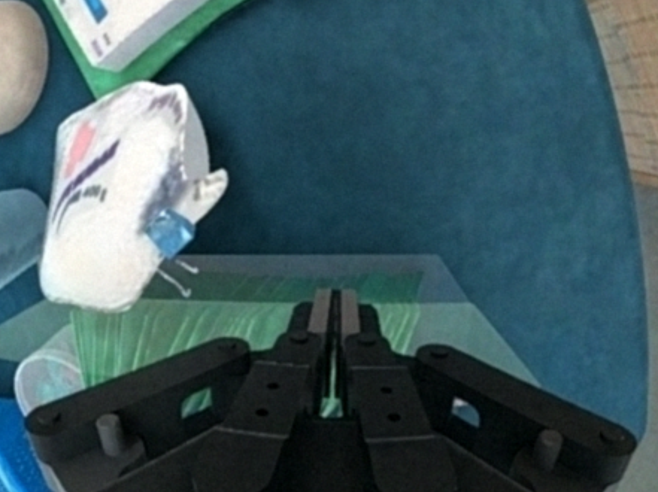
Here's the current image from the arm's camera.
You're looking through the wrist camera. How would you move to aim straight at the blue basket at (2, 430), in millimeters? Just 307 mm to the left and 174 mm down.
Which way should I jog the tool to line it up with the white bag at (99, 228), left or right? Left, judging by the image.
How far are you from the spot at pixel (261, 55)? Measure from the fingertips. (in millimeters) 215 mm, roughly.
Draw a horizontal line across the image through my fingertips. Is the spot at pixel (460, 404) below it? Yes.
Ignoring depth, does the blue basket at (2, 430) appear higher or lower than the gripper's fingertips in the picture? The blue basket at (2, 430) is lower in the picture.
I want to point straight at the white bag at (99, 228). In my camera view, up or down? Needs to go up.
